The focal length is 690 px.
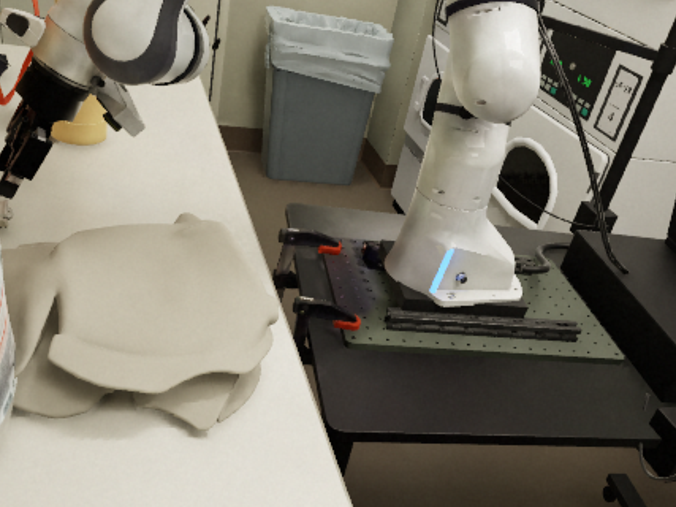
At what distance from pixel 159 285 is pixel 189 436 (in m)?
0.182

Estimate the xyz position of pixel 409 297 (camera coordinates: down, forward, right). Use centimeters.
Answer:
(6.5, 101.3, 10.6)

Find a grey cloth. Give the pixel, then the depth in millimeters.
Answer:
(163, 344), 728 millimeters

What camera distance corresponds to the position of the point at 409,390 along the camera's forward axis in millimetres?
920

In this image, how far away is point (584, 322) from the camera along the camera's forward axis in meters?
1.140

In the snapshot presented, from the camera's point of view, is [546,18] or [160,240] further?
[546,18]

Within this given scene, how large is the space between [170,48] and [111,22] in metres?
0.061

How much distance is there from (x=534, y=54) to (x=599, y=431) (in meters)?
0.507

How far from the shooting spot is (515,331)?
1.057m

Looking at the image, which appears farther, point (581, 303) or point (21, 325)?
point (581, 303)

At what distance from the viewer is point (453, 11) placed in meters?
0.862

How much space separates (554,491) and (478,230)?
1304 mm

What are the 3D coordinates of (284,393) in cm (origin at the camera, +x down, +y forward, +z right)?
(16.0, 77.9, -6.1)

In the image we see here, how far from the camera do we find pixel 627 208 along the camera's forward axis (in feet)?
6.754

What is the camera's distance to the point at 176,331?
74.2 cm

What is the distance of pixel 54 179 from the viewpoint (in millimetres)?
1101

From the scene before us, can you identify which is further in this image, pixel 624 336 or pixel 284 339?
pixel 624 336

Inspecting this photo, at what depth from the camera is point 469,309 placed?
1.038m
